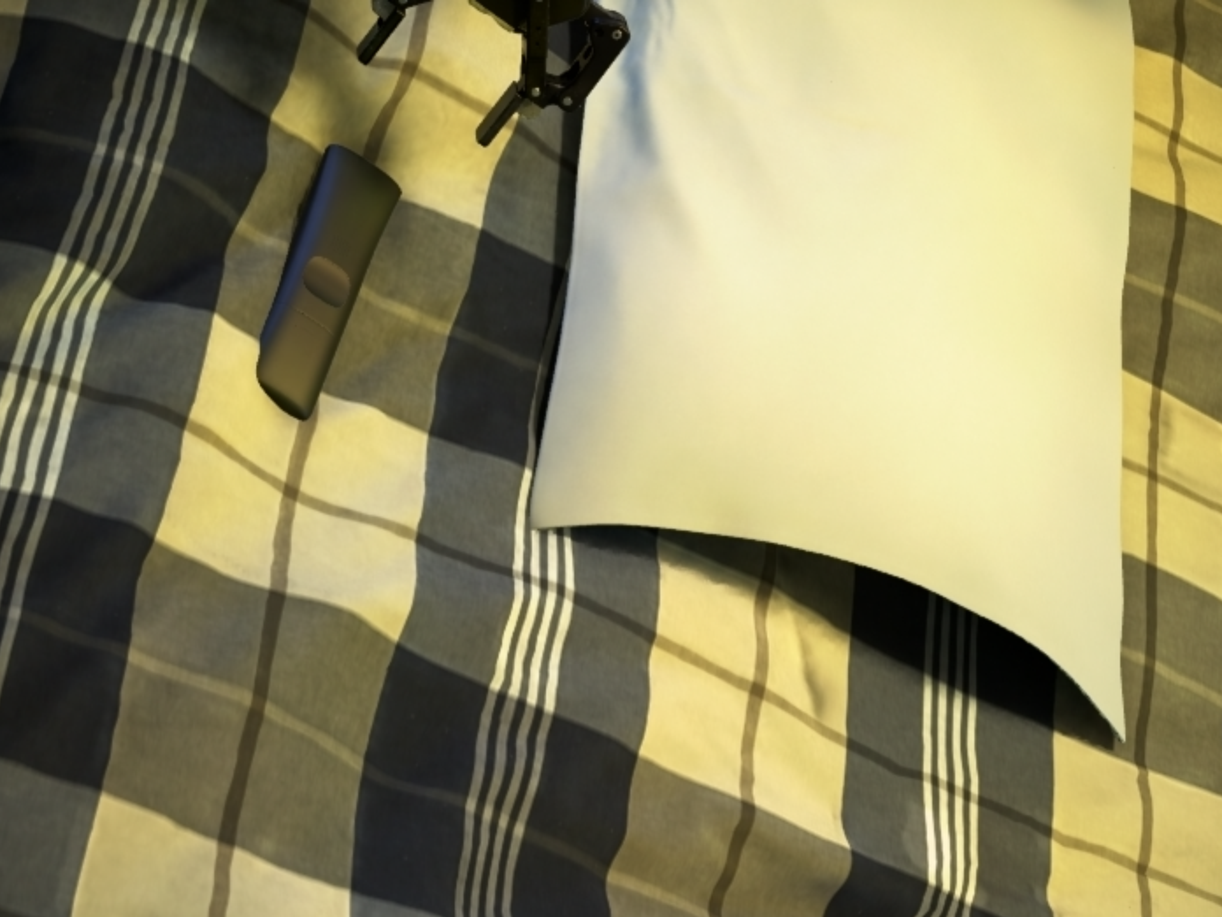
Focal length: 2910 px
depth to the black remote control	1.7 meters
